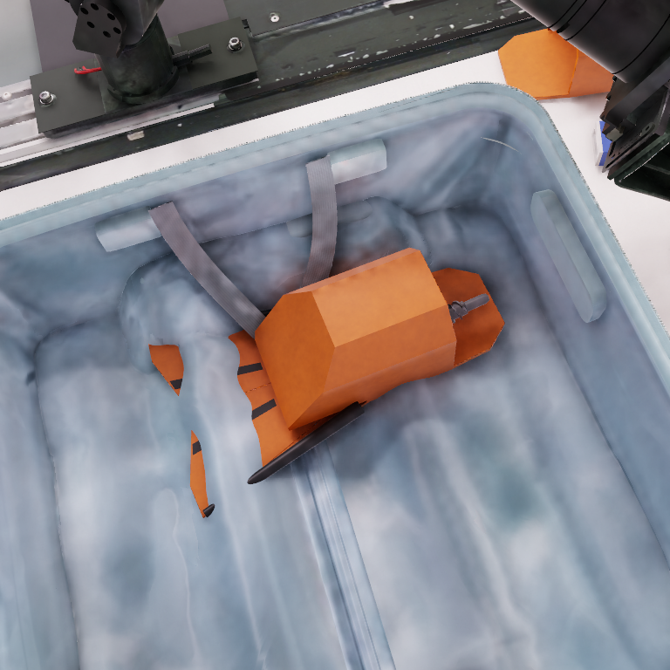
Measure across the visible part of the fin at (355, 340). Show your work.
True size ≈ 18.9 cm
Edge pixels: (249, 401), (472, 273)
Apparent size = √((472 - 249)² + (401 - 273)²) = 257 px
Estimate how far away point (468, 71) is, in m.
0.720
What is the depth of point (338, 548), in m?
0.537
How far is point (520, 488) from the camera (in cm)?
54.6
